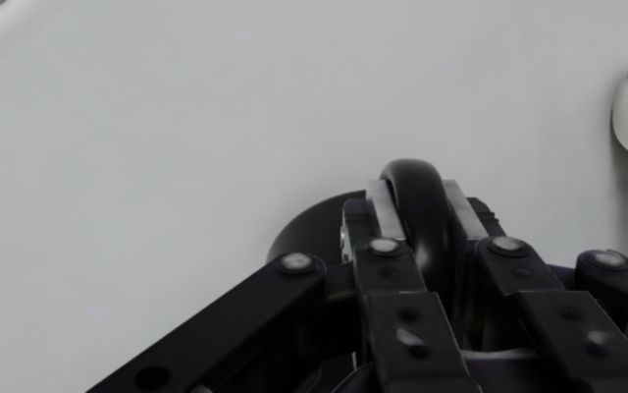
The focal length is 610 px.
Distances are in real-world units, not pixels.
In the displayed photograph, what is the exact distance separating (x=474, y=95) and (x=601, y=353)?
170 millimetres

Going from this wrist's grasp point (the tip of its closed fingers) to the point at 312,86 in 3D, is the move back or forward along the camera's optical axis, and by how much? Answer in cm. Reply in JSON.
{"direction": "forward", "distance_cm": 5.7}

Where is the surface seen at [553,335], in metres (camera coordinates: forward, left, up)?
(0.090, -0.035, -0.021)

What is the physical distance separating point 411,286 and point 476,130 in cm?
15.5

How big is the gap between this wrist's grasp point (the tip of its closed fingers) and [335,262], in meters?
0.032

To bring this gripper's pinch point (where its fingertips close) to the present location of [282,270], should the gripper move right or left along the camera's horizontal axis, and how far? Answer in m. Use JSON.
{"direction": "left", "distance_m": 0.032}

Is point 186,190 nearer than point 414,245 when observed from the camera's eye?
No

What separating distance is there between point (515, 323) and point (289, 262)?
4.2cm

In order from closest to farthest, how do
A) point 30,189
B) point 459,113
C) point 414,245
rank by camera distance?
point 414,245 < point 30,189 < point 459,113

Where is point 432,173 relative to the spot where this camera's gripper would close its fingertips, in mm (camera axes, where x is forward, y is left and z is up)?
(-17, -4, 11)

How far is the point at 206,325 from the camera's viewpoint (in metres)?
0.099

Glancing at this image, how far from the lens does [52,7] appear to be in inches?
7.69

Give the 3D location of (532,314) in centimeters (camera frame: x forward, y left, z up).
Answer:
(9.5, -3.4, -1.8)

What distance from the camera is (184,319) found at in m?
0.262

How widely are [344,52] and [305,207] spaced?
6.5 centimetres

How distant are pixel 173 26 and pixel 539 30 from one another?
0.138 metres

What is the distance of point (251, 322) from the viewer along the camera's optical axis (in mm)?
100

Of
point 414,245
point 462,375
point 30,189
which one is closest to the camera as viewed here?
point 462,375

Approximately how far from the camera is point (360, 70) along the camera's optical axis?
8.96 inches

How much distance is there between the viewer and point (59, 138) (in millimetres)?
215

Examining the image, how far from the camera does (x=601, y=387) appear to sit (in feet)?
0.251

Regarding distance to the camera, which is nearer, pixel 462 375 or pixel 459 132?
pixel 462 375

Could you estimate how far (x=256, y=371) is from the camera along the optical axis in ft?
0.361

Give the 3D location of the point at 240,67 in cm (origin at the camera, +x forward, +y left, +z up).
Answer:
(21.7, 2.6, 4.6)

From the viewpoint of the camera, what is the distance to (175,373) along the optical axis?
0.290 ft

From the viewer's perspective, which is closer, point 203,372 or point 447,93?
point 203,372

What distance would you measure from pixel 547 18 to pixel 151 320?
20.1 cm
